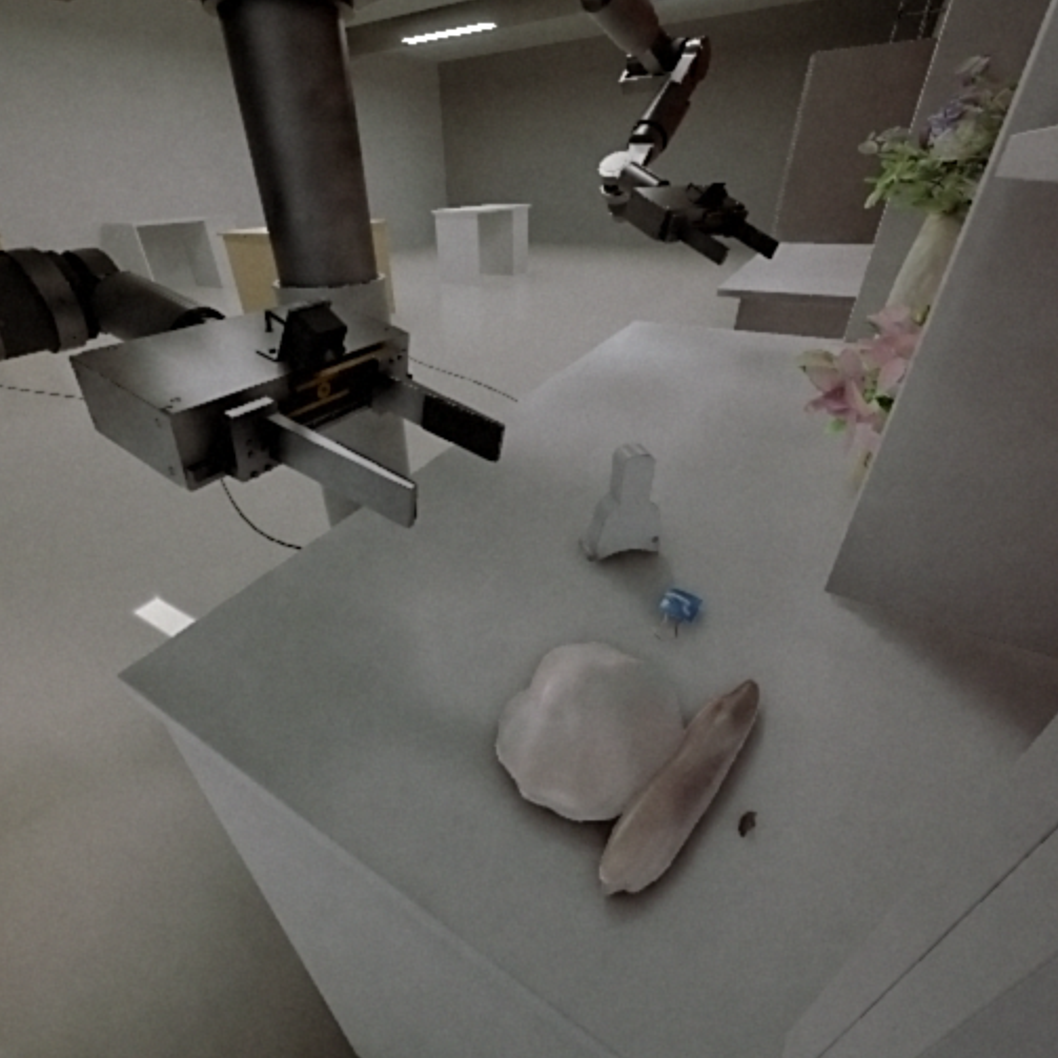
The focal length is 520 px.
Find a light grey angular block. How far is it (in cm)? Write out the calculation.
Location: (619, 520)
Opposite edges: (613, 454), (621, 550)
Span in pixels = √((621 − 613)² + (550 − 454)²) = 96 px
Real span ≈ 7.5 cm
Depth = focal length × real span ÷ span in pixels = 520 × 7.5 ÷ 96 = 40.6 cm
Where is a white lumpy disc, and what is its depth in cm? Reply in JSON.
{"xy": [581, 762], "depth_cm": 24.4}
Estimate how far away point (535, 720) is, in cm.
26.5
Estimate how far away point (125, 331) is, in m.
0.336
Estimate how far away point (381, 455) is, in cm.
82.9
